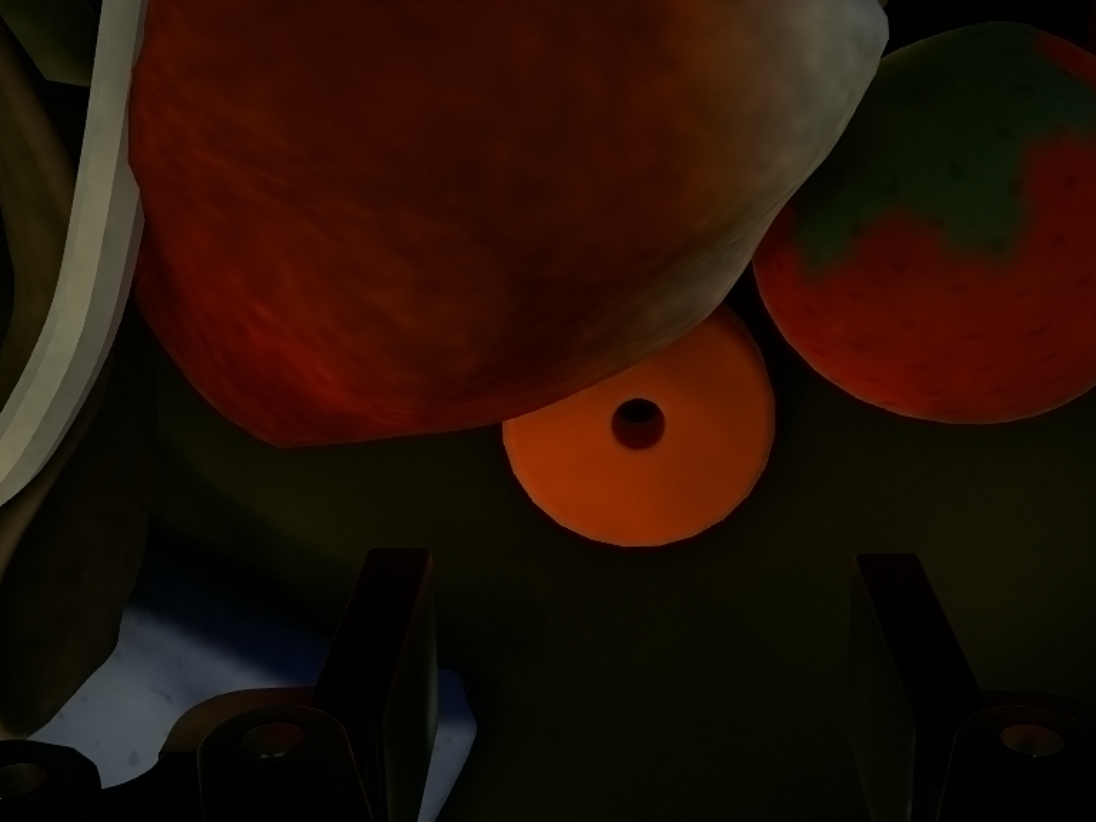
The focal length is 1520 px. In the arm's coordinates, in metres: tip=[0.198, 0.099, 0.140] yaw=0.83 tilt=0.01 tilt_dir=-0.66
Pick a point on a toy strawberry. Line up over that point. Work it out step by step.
Toy strawberry: at (1042, 167)
Going straight down, the gripper lands at: (636, 489)
Offset right in the image: about 0.043 m
Offset up in the image: about 0.050 m
Image right, in the arm's axes = (cos(yaw), sin(yaw)) = (cos(0.83), sin(0.83)) = (0.675, 0.738)
Image up, in the arm's axes = (-sin(yaw), cos(yaw)) = (-0.738, 0.675)
Move = offset right * image right + offset up * image up = 0.043 * (0.675, 0.738) + 0.050 * (-0.738, 0.675) = (-0.008, 0.065) m
New position = tip + move = (0.198, 0.099) + (-0.008, 0.065) = (0.190, 0.164) m
Length of the move = sqrt((-0.008)^2 + 0.065^2) = 0.065 m
Lined up before the move (within 0.02 m)? 0.065 >= 0.02, so no
